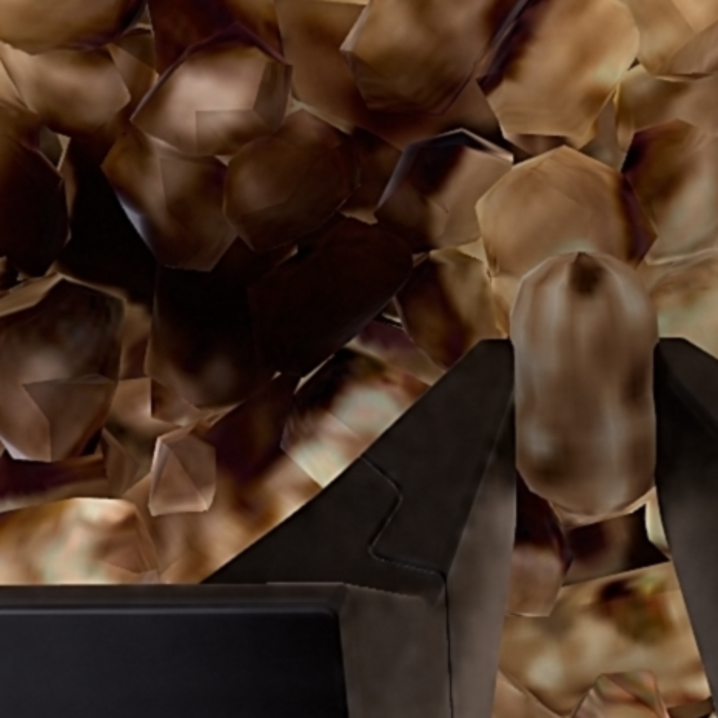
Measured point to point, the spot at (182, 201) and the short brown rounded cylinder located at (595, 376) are 6.3 centimeters apart.
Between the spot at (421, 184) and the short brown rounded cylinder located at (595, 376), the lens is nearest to the short brown rounded cylinder located at (595, 376).
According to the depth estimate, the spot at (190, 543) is 14.4 centimeters from the camera.
